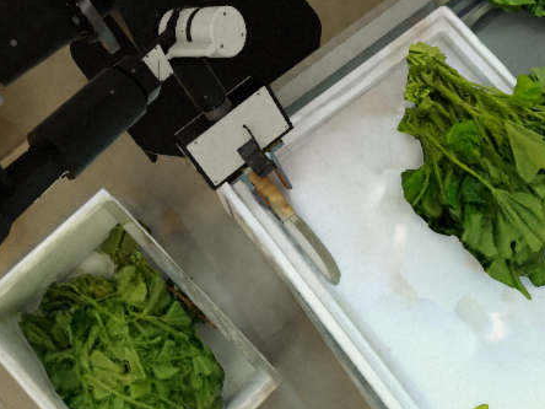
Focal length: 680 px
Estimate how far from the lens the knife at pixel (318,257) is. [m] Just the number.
1.00
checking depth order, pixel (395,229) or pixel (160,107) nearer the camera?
pixel (395,229)
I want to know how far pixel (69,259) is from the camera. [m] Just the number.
1.72
